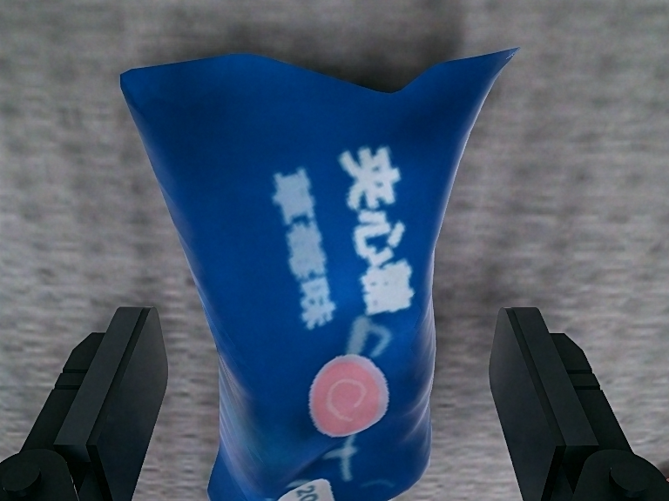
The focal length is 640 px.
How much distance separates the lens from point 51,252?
142mm

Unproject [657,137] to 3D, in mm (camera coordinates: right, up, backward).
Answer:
(65, 23, -129)

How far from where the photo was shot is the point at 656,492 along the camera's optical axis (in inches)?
3.52

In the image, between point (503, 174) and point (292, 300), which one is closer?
point (292, 300)

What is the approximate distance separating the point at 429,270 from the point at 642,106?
2.22 inches

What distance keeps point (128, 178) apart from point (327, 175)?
0.05 metres

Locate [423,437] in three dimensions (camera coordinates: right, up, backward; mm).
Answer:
(22, -45, -154)

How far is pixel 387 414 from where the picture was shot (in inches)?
5.15

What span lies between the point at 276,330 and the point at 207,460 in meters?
0.10

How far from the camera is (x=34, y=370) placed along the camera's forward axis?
162 mm

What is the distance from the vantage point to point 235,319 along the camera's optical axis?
0.339 ft

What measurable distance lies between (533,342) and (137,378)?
0.241 feet

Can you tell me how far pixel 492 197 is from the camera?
0.444 feet

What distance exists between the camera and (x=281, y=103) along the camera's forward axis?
9.0 cm

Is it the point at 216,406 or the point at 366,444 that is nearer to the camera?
the point at 366,444

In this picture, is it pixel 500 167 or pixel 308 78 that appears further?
pixel 500 167

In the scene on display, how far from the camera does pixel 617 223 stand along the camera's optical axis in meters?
0.14
